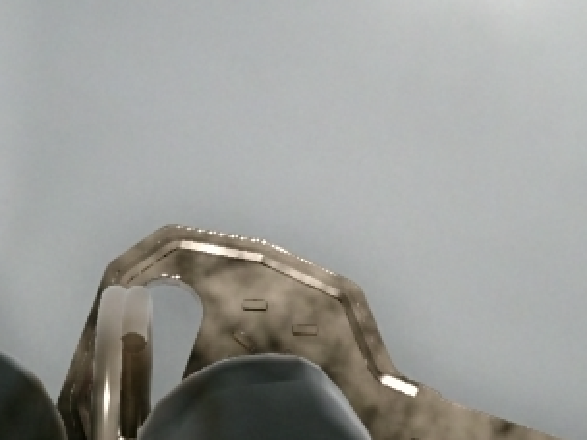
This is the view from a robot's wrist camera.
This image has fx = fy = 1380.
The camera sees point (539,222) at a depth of 5.4 inches.
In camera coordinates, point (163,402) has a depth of 3.0 inches.
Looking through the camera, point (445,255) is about 5.3 inches away.
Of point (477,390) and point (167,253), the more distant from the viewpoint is point (477,390).
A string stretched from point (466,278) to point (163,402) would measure 2.4 inches.
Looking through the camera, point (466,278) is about 5.3 inches away.
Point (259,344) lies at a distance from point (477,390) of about 1.8 inches.
